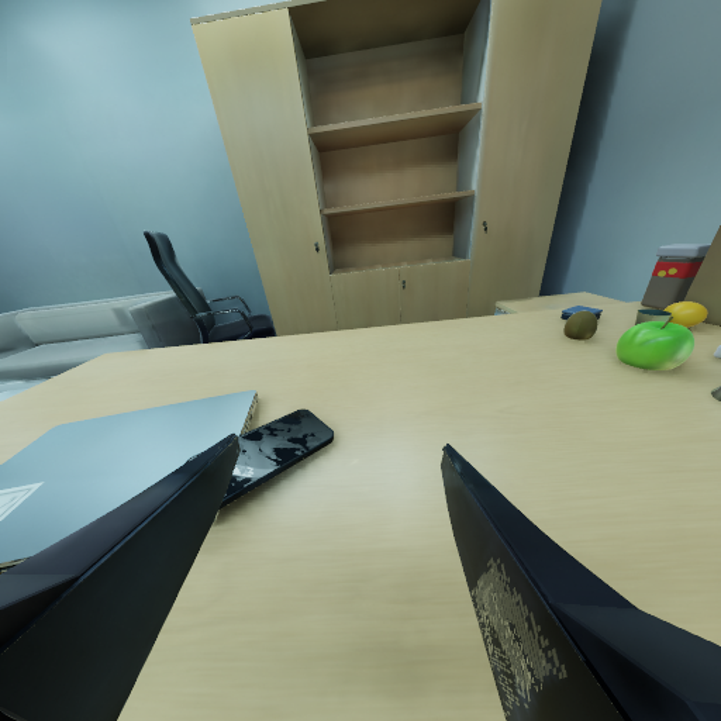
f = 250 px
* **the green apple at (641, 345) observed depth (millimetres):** 395
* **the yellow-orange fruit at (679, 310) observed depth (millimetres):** 507
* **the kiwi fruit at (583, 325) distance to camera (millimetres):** 503
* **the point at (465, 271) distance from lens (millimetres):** 1699
